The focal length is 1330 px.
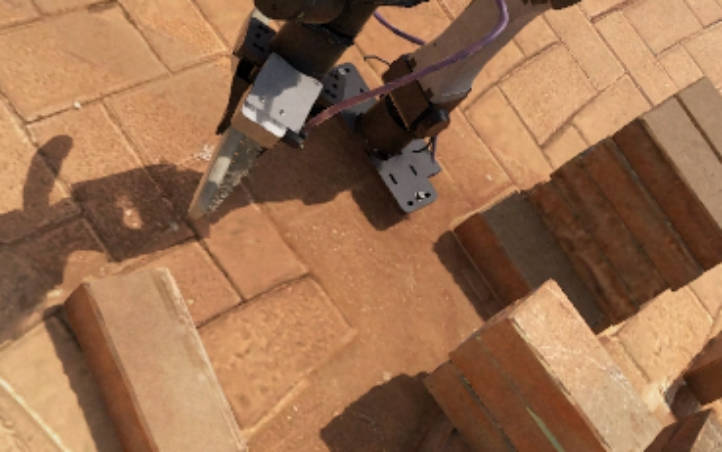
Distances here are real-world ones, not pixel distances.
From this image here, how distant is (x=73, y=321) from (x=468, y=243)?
21.91 inches

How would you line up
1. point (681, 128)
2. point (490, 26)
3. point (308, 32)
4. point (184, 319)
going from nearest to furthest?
1. point (308, 32)
2. point (184, 319)
3. point (490, 26)
4. point (681, 128)

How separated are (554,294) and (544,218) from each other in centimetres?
30.5

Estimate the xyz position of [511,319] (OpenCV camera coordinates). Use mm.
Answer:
(151, 94, 1319)

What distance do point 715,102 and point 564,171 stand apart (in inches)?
8.72

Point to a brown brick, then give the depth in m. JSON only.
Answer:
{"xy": [711, 451], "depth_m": 1.471}

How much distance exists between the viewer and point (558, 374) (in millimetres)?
1317

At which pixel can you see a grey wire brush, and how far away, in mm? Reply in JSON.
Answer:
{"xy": [208, 192], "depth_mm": 1153}

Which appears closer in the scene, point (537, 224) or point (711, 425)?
point (711, 425)

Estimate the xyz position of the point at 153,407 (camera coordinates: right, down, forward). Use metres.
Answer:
(-0.187, 0.164, 1.205)

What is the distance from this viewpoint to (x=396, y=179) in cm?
157.1

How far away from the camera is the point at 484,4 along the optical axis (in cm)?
135.8

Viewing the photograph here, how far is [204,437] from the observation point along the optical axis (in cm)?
122.1

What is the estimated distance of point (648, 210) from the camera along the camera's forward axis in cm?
156.9

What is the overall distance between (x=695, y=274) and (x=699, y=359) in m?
0.29

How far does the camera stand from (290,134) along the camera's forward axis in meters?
1.12

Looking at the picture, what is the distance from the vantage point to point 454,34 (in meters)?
1.40

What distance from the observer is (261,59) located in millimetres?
1146

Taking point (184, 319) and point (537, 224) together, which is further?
point (537, 224)
